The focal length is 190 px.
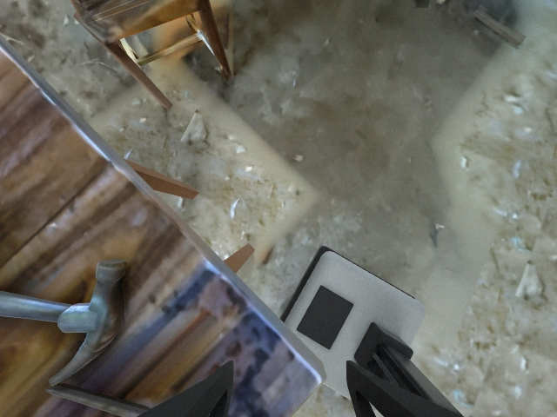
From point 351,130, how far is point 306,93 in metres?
0.310

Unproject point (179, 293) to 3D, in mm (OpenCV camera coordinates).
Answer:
(-118, 101, 231)

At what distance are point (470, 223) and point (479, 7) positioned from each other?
3.825ft

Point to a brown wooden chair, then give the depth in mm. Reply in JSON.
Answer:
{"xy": [113, 23], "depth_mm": 602}

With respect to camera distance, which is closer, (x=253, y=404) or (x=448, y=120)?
(x=253, y=404)

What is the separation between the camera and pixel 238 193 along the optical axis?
0.995 m

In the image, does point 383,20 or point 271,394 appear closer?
point 271,394

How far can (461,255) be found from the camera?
973 millimetres

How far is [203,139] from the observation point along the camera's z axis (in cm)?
101.3

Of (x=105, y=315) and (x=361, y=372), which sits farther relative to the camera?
(x=105, y=315)

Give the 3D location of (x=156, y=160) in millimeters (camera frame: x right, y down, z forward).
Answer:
(-635, -251, 1005)

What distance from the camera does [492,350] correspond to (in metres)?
0.940

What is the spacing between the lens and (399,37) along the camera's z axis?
1.050 m

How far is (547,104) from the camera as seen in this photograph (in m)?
1.023

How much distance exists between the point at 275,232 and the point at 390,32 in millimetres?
1249

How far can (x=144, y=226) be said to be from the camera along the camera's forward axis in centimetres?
23.7

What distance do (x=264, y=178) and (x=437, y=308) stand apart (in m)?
1.080

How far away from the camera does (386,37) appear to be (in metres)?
1.050
